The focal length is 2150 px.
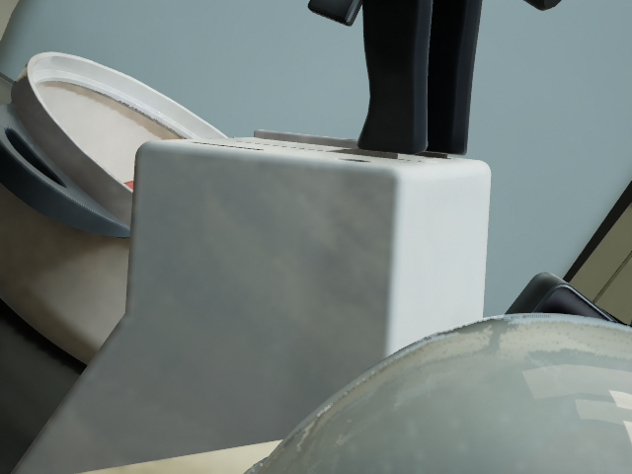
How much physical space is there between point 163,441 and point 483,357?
219mm

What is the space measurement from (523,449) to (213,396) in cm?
22.9

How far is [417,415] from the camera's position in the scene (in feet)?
0.883

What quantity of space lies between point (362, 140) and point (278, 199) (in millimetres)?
32

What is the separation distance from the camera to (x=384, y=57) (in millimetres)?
490

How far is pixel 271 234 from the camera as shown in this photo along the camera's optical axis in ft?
1.558

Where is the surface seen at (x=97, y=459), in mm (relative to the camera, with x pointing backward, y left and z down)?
(-492, 50, 51)

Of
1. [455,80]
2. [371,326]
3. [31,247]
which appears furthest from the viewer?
[31,247]

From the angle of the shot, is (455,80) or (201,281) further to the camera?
(455,80)

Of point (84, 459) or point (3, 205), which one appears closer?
point (84, 459)

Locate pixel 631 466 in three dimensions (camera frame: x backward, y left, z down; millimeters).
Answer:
(-255, -37, 27)

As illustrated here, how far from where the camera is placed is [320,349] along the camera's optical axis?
0.472 meters

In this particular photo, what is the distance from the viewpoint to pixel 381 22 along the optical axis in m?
0.489

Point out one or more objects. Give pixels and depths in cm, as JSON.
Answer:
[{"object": "kitchen knife", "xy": [388, 45], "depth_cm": 49.0}]

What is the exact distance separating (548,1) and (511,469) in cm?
70.4

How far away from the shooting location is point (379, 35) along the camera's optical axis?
1.607ft

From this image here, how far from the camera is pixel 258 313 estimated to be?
1.564 feet

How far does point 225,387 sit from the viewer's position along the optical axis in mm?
480
